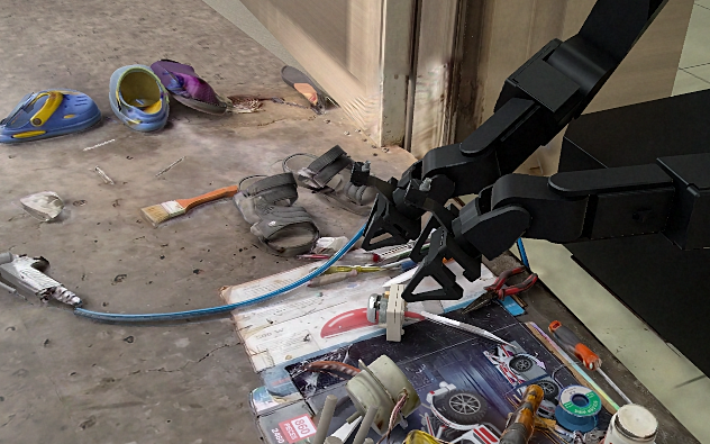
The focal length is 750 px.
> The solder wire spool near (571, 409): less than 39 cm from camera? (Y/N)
N
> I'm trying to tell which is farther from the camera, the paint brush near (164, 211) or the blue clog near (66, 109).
blue clog
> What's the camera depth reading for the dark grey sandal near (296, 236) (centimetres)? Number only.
125.9
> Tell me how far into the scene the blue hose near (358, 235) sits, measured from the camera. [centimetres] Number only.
122.6
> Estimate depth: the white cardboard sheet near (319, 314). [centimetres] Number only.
112.0
